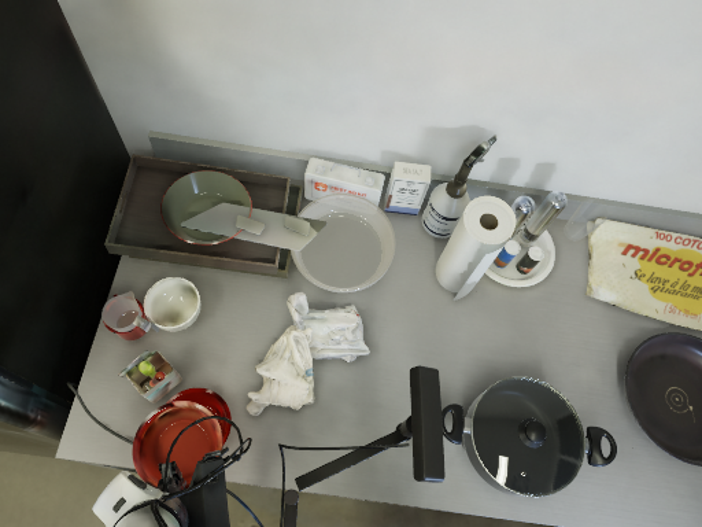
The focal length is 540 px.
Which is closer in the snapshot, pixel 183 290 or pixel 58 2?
pixel 58 2

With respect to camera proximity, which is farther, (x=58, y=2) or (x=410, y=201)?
(x=410, y=201)

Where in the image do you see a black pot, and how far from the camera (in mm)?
[460,423], 1164 mm

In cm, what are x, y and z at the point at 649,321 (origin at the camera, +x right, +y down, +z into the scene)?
(77.7, 15.2, 141.9)

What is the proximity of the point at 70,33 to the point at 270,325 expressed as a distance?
30.04 inches

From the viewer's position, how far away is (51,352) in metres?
1.232

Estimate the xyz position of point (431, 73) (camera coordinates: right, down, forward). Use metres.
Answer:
(0.165, -0.390, 1.119)

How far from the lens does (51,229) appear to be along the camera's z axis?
1159 mm

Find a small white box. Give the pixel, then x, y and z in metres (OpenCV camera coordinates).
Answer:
[346, 181], at (-0.012, -0.205, 1.369)

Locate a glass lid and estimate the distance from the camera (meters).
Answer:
(520,409), 1.166 meters

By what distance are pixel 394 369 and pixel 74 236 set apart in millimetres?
812

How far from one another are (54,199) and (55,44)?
1.018ft

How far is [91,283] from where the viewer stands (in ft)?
4.543

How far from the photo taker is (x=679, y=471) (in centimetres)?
126.9

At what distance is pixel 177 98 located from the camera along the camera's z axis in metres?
1.286

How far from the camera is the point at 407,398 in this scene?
4.217 feet

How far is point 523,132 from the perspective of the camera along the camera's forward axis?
4.094 ft

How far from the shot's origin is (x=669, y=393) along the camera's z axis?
1335 mm

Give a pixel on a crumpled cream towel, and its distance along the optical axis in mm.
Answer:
[294, 375], 1248 mm

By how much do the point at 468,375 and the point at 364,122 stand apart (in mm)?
654

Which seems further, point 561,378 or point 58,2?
point 561,378
